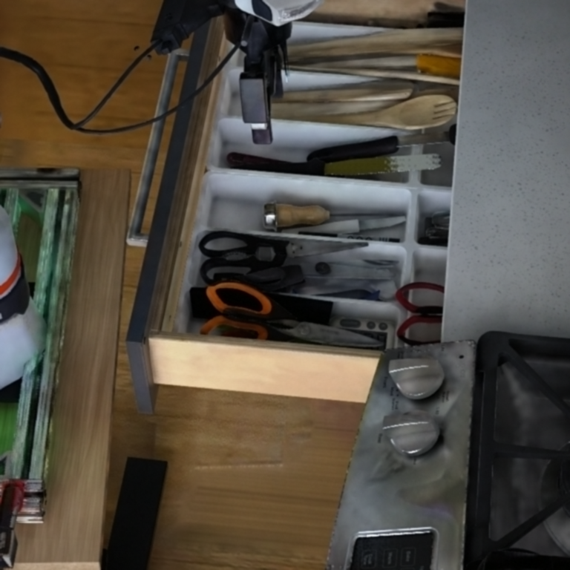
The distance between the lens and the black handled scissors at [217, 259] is 1.9 metres.
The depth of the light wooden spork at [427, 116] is 2.0 metres.
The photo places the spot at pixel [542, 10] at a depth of 2.0 metres.
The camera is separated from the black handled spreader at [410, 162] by 2.0 metres.
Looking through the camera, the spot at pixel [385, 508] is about 1.6 metres away.
